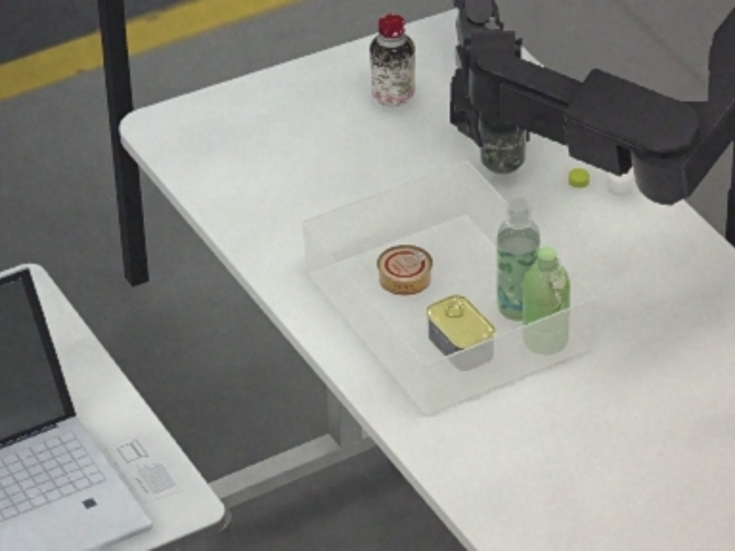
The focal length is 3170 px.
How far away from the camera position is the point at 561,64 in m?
5.907

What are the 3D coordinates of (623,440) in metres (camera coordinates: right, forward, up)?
(0.326, 4.043, -0.211)

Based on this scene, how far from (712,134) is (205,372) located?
5.173ft

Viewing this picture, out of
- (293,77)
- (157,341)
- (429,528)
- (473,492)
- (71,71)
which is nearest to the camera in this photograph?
(473,492)

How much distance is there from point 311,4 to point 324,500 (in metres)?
1.343

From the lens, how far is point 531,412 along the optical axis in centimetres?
408.8

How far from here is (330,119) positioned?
4.563 m

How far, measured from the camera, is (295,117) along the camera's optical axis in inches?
179.84

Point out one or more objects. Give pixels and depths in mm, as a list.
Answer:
- red capped bottle [393,67]: 4527 mm

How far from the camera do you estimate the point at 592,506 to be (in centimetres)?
395.6

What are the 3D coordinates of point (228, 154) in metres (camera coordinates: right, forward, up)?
(-0.197, 4.508, 0.173)

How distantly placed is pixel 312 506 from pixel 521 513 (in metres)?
1.130

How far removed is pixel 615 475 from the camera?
13.112 feet

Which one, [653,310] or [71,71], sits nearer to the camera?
[653,310]

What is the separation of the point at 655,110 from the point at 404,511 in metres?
1.287

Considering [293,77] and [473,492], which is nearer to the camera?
[473,492]

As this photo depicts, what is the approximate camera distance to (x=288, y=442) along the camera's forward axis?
5154 millimetres

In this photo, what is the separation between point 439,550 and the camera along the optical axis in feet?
16.279
